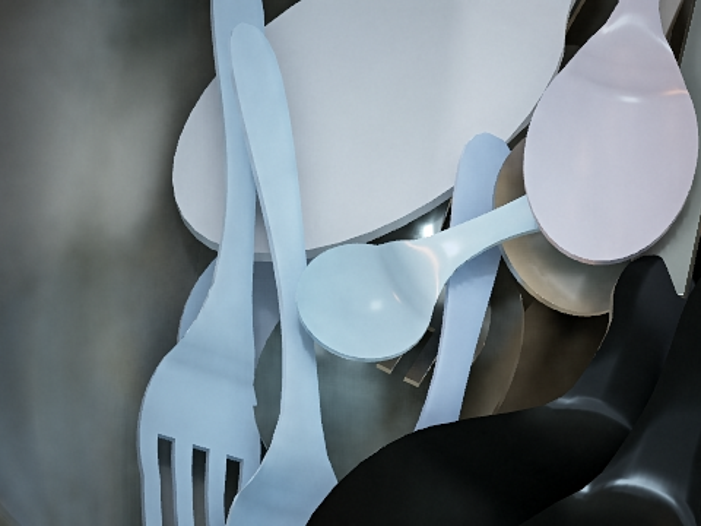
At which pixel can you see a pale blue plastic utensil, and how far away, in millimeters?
(279, 478), 373 millimeters

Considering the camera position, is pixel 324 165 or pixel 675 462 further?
pixel 324 165

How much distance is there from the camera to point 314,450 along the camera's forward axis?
377 mm

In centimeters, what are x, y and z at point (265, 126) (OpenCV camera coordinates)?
(-1.9, -3.0, 41.6)

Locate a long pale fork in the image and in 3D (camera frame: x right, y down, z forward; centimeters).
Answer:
(206,370), at (-3.0, 2.2, 39.0)

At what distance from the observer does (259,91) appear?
1.386 ft

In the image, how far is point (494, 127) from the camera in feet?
1.38

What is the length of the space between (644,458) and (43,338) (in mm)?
113

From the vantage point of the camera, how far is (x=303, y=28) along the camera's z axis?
0.45 metres

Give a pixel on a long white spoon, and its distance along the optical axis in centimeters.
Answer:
(611,126), 41.7 centimeters

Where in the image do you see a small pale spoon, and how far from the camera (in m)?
(403, 285), 0.392 m

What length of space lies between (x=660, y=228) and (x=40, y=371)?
13.5 cm

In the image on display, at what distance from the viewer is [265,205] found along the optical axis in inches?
15.79

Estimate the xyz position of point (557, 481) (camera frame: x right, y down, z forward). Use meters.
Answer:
(0.040, 0.042, 0.359)

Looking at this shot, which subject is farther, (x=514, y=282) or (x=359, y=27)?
(x=359, y=27)

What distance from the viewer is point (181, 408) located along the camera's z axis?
1.258ft

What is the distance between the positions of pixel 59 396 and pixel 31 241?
0.03m

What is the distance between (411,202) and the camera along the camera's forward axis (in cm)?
40.9

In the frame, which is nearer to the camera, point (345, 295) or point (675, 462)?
point (675, 462)

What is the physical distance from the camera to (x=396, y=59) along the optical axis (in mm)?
440

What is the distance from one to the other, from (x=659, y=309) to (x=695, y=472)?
1.77 inches
